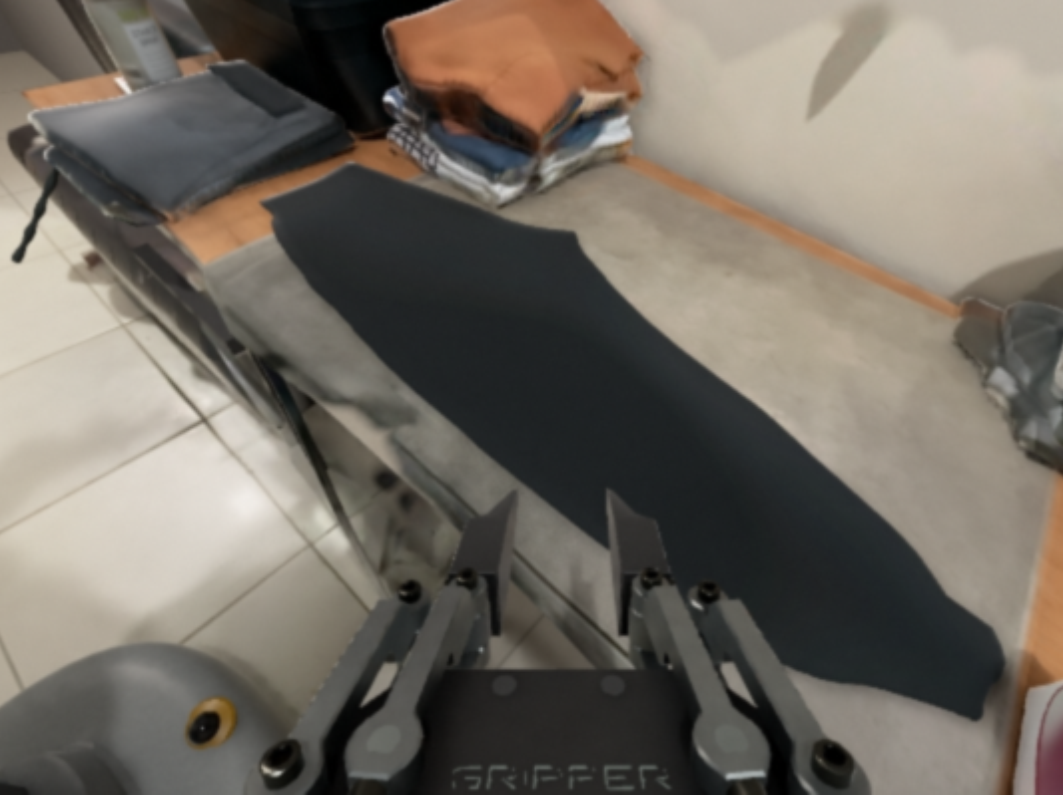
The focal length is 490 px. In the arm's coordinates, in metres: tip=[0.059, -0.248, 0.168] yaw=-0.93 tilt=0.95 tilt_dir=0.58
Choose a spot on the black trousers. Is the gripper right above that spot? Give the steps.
Black trousers: at (740, 509)
Going straight down, the gripper lands at: (545, 587)
Offset right in the picture ≈ 0.123 m
Offset up in the picture ≈ 0.051 m
Picture right, in the arm's axes = (cos(yaw), sin(yaw)) = (cos(-0.93), sin(-0.93)) = (0.598, -0.802)
Picture up, in the arm's axes = (-sin(yaw), cos(yaw)) = (0.802, 0.598)
Move = offset right × picture right + offset up × picture up = 0.123 × (0.598, -0.802) + 0.051 × (0.802, 0.598) = (0.114, -0.068) m
New position = tip + move = (0.059, -0.248) + (0.114, -0.068) = (0.173, -0.316) m
Length of the move = √(0.114² + (-0.068)²) = 0.133 m
Lined up (within 0.02 m)? 0.133 ≥ 0.02, so no
